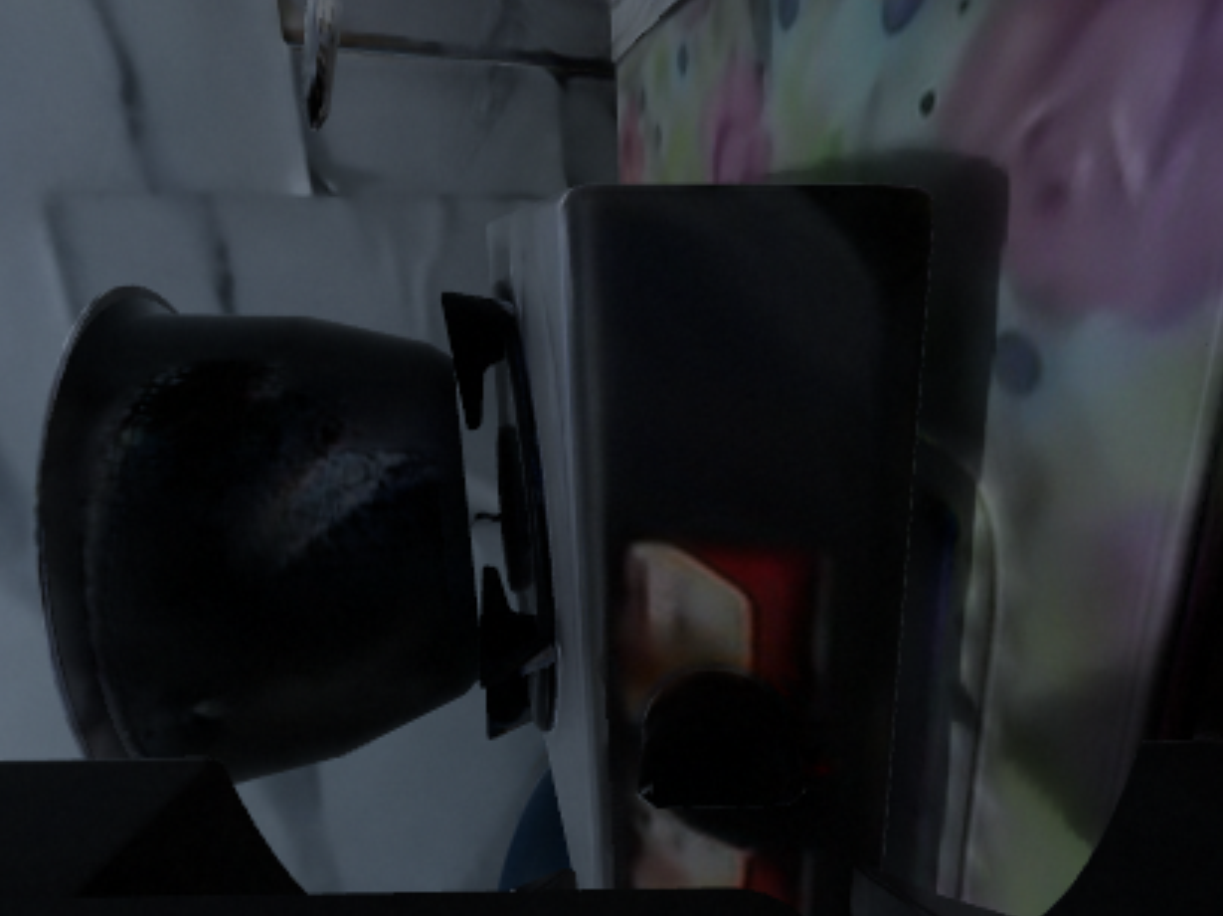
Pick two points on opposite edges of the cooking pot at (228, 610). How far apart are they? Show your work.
True size ≈ 18.0 cm
Edge pixels: (233, 313), (278, 772)
Size in pixels = √((278 − 233)² + (772 − 313)²) = 461 px
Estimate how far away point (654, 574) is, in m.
0.176
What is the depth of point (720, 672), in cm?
18.0
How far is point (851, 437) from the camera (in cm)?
16.1
